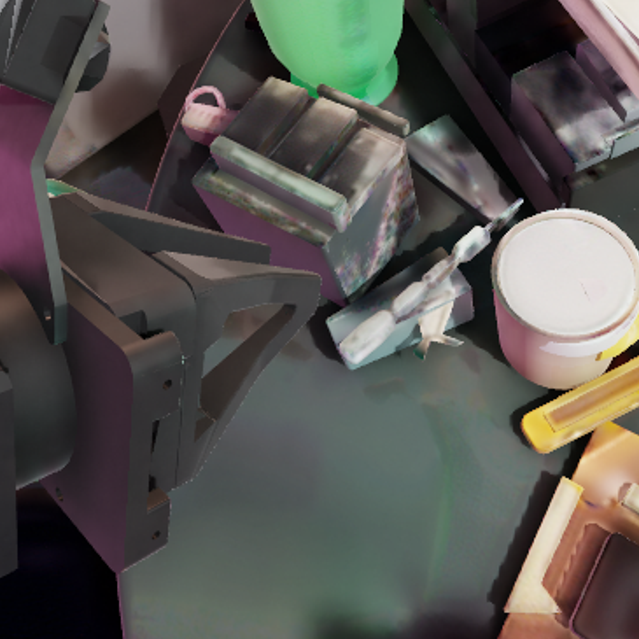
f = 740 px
Along the viewing direction, how far away is the dark ridged block near [289, 165], in mm?
Answer:
305 millimeters
how far away is the grey rectangular block near [457, 301] from the dark ridged block near [289, 165]
[mm]
Answer:
92 millimeters
What distance is the grey rectangular block near [457, 301] from the camera at, in mm?
Answer:
319 millimeters
How far apart, point to point, are the lumpy segmented rod near [379, 330] and pixel [67, 34], in mm?
Answer:
192 millimeters
how much farther is the lumpy segmented rod near [379, 330] compared to the reddish-brown rectangular holder near [617, 625]
[mm]
Answer:
42 millimeters
What depth would a depth sensor at the camera report for pixel [335, 226], in mm?
Answer:
292 millimeters
I need to know which of pixel [342, 163] and pixel [193, 470] is farther from the camera.
Answer:
pixel [342, 163]
